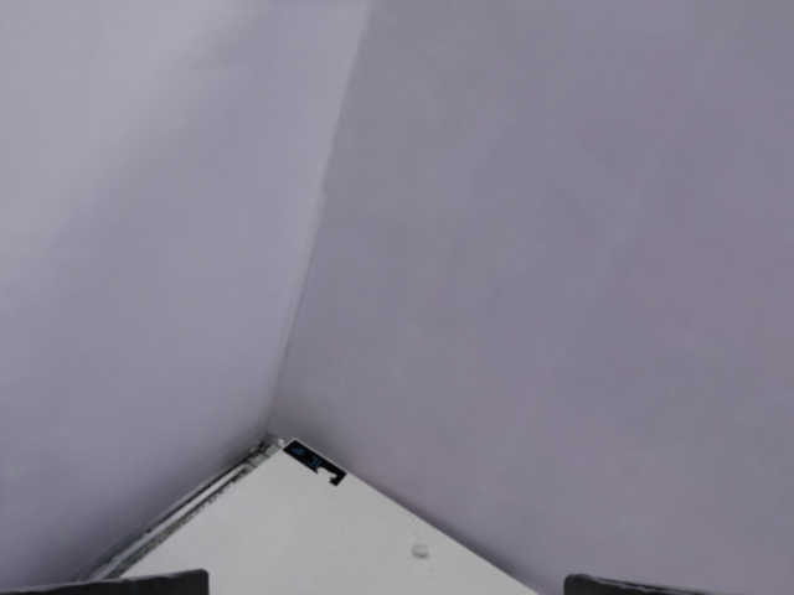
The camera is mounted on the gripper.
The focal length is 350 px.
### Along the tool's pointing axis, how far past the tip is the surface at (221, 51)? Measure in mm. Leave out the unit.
271

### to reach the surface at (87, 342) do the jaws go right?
no

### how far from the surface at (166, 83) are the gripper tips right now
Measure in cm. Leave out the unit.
37.1

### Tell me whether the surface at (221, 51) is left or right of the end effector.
left

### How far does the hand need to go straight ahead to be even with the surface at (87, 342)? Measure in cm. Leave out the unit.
23.4

